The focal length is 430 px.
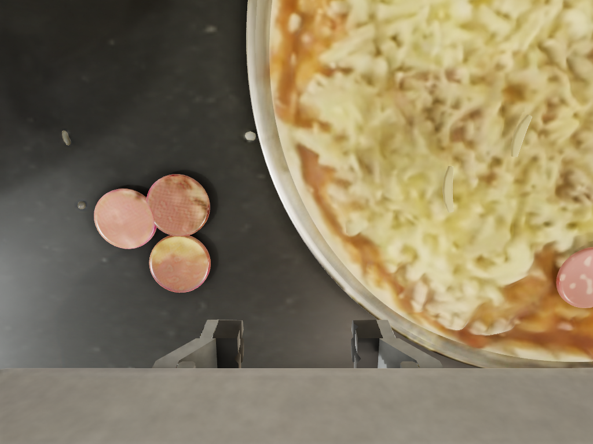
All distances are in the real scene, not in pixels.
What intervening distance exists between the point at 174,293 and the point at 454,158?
17.1 centimetres

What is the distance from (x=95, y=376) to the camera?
0.407 ft

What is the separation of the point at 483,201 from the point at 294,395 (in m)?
0.15

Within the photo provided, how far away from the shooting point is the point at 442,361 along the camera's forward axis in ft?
0.85

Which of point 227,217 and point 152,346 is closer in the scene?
point 227,217

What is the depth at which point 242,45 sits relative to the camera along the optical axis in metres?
0.21

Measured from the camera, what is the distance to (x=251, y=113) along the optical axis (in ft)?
0.73

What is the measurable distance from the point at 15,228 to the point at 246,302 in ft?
0.45

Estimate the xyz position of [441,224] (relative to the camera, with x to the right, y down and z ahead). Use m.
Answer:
(0.073, 0.001, 0.218)

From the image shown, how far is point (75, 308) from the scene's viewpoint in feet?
0.84

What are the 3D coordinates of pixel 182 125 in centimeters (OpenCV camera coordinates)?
(-6.0, -5.1, 22.6)

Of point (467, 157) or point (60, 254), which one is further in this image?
point (60, 254)

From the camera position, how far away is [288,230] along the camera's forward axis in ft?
0.79

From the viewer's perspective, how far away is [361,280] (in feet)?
0.76

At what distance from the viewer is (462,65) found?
0.20 meters

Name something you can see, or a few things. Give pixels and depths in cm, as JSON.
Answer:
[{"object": "sausage slice", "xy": [187, 255], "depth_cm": 24.0}, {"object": "cheese shred", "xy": [449, 187], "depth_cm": 20.9}]

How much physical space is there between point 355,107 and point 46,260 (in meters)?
0.19
